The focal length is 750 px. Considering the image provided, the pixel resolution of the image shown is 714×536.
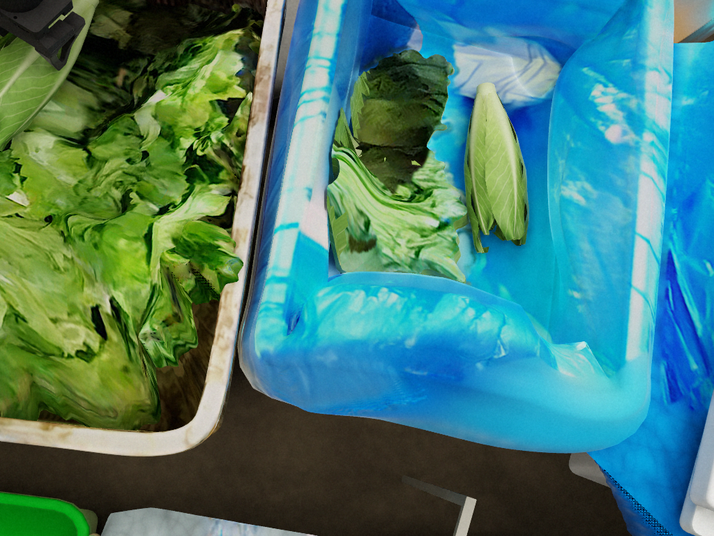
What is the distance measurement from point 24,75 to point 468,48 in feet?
1.99

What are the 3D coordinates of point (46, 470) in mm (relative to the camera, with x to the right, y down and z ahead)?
(-587, 382, 1420)

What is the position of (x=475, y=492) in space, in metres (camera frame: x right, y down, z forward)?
(0.234, 0.444, 1.489)

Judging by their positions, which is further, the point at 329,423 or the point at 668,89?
the point at 329,423

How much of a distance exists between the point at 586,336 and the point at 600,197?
16.9 cm

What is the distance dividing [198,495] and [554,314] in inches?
31.57

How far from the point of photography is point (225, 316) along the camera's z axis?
2.898 ft

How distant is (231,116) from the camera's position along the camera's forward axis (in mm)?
1014

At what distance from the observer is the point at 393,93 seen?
41.90 inches

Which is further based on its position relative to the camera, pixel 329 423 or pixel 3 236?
pixel 329 423

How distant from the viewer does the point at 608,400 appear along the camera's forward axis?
0.83 m

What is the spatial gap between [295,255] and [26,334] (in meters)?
0.37

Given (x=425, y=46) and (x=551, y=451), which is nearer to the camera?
(x=551, y=451)

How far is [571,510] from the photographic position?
149.9cm

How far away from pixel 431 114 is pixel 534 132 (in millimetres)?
153

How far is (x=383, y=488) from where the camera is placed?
1473 millimetres

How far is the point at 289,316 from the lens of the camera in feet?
2.72

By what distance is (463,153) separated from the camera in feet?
3.50

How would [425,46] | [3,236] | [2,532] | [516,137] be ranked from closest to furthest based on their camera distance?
[3,236] → [516,137] → [425,46] → [2,532]

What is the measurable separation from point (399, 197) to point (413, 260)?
94 millimetres

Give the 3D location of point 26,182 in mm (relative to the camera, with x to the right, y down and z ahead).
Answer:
(-413, -107, 940)

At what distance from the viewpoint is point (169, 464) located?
1.44m

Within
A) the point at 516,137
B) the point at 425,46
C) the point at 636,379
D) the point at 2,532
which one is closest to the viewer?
the point at 636,379
